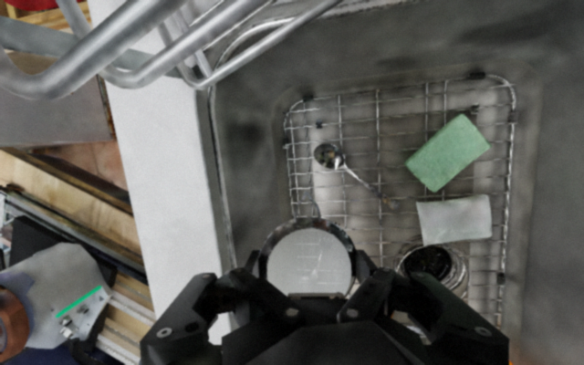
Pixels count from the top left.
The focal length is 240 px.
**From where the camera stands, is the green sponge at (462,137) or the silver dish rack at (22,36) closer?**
The silver dish rack is nearer.

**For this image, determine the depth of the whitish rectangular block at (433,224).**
That's 38.0 cm.

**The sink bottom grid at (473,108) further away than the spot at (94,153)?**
No

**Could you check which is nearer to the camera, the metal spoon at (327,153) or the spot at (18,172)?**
The metal spoon at (327,153).

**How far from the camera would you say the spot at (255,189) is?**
It's about 32.0 cm away.

